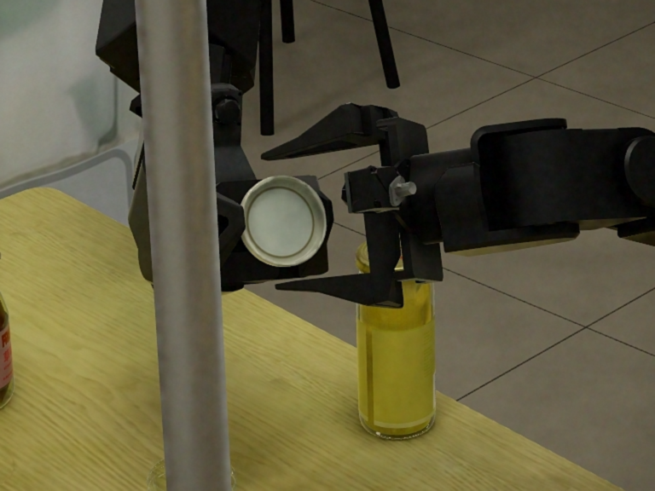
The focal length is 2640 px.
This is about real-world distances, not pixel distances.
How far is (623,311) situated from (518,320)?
146 mm

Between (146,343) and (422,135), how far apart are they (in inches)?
17.04

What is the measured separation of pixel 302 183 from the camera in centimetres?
171.5

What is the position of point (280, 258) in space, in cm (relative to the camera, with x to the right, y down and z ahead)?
(-3.1, 0.9, 171.0)

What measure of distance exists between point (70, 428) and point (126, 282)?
0.23 metres

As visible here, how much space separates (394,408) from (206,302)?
38.54 inches

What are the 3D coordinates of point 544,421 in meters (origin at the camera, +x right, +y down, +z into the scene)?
(0.278, 0.225, 3.379)

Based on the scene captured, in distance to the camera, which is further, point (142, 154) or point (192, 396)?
point (142, 154)

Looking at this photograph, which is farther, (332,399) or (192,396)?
(332,399)

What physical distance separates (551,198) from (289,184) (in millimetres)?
191

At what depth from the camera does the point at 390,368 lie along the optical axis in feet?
6.19

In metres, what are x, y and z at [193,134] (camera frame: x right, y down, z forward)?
(-0.046, -0.038, 0.901)

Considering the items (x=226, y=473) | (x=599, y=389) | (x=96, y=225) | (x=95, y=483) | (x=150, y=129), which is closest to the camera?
(x=150, y=129)

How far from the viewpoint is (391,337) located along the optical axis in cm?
187.5

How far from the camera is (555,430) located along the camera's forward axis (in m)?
3.36

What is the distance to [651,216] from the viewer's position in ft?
5.43

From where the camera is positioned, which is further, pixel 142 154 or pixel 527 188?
pixel 142 154

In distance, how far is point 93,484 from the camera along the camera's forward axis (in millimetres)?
1873

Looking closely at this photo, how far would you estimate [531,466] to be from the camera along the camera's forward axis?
6.164 ft

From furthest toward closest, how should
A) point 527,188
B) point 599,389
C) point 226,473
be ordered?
point 599,389 → point 527,188 → point 226,473

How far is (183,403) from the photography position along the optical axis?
0.95 meters

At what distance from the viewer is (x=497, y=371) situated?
349.6 cm

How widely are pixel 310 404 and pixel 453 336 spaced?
1.63 meters
